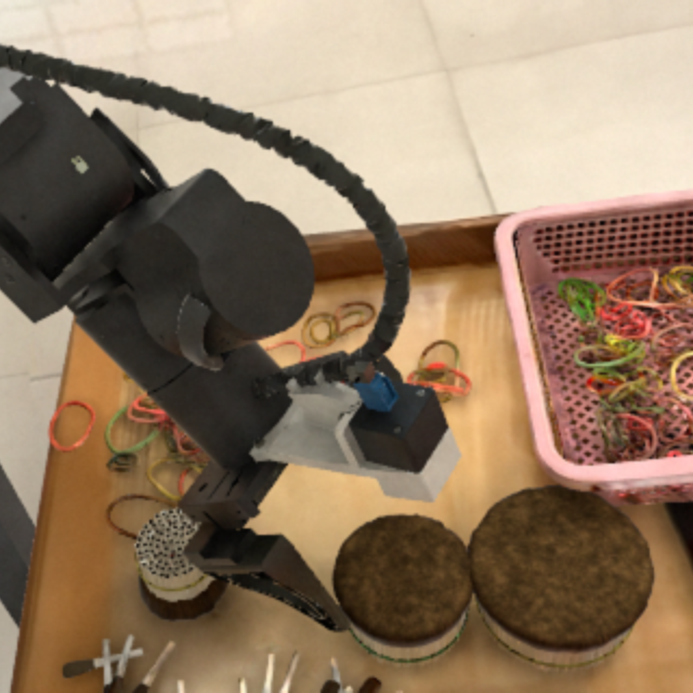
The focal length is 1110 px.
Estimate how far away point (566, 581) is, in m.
0.565
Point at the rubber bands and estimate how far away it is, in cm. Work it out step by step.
Location: (622, 354)
Opposite edges: (580, 347), (644, 353)
Span in pixels = sqrt((644 - 580)^2 + (353 - 347)^2) = 64 px
Physical span ≈ 3.8 cm
Distance from the camera = focal length * physical span / span in pixels = 1110 * 3.8 / 64 = 65.9 cm
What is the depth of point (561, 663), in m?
0.573
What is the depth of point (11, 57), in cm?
45.1
